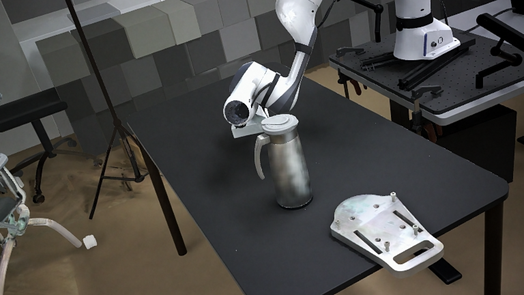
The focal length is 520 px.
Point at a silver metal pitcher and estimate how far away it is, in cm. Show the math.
Position in the image: (286, 183)
Endpoints: (260, 176), (306, 165)
Size in the image = √((306 − 260)² + (176 − 165)²) = 47 px
True size ≈ 12.0 cm
Distance from the camera = focal length × true size / size in the image = 520 × 12.0 / 47 = 132.8 cm
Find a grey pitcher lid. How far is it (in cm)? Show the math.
Position in the image: (279, 121)
Endpoints: (262, 128), (297, 120)
Size in the image = √((297 − 262)² + (128 − 120)²) = 36 px
True size ≈ 8.7 cm
Distance from the camera = focal length × true size / size in the image = 520 × 8.7 / 36 = 125.7 cm
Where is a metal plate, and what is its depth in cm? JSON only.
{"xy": [387, 217], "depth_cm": 122.6}
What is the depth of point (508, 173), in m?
2.330
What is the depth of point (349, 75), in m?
1.943
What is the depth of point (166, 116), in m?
2.025
